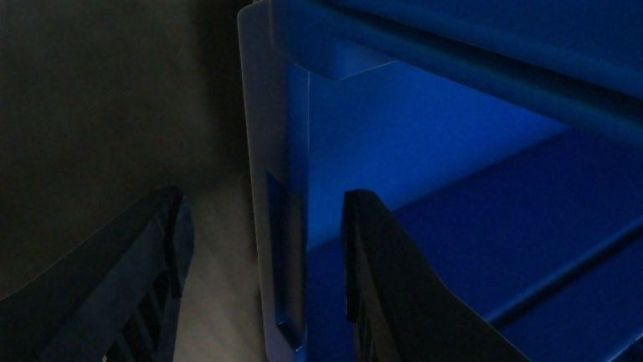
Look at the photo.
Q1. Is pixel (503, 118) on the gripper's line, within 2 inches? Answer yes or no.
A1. No.

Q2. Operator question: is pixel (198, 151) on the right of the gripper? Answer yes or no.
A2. No.

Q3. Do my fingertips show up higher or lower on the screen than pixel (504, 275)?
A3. Higher.

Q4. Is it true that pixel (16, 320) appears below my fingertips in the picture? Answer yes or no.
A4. Yes.

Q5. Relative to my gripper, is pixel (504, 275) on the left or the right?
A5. Right.

